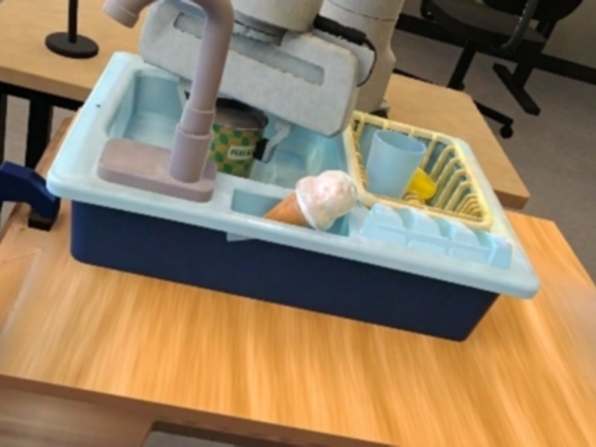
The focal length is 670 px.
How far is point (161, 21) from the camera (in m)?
0.590
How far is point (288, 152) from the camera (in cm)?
73.2
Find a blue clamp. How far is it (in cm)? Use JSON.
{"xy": [42, 218], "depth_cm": 55.6}
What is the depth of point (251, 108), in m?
0.639
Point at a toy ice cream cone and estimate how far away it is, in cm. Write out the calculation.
Position in the image: (321, 190)
Edge pixels: (296, 187), (332, 223)
Span in the image = sqrt((332 - 296)**2 + (223 - 187)**2) = 51 px
Real span ~ 3.9 cm
Depth = focal length * real span / span in the image = 670 * 3.9 / 51 = 51.2 cm
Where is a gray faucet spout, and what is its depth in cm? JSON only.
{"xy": [211, 77], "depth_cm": 45.6}
